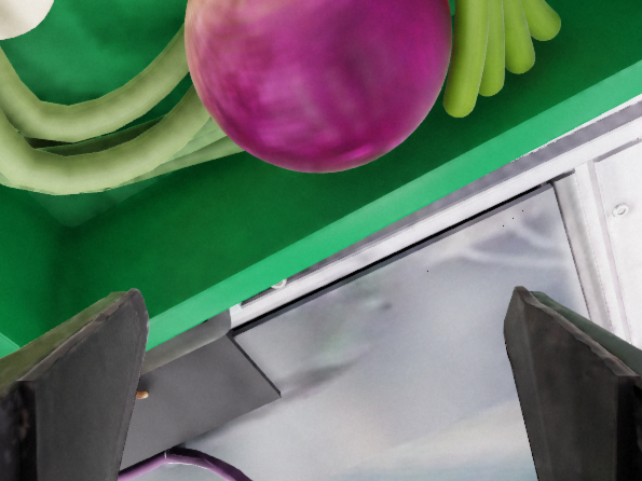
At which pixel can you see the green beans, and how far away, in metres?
[4, 101], 0.176 metres

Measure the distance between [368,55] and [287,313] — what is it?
18.3 cm

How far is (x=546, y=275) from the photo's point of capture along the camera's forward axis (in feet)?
1.102

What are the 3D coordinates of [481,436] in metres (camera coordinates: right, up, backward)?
(0.095, -0.115, -0.417)

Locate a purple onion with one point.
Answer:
(306,14)

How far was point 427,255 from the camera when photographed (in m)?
0.311

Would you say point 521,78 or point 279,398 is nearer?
point 521,78

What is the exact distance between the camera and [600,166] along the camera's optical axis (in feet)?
0.988

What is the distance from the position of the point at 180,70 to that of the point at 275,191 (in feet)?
0.161

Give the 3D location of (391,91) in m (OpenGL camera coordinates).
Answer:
(0.016, 0.033, -0.157)

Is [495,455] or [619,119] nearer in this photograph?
[619,119]

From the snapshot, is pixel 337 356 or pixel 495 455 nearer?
pixel 337 356

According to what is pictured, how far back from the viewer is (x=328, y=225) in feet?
0.685

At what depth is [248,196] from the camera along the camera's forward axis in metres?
0.231

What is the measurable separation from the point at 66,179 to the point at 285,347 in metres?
0.167

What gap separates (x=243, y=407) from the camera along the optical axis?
349mm

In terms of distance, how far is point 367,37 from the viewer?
0.492 feet

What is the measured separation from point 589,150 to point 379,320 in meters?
0.120

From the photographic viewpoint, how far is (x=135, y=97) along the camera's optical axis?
19.5 centimetres
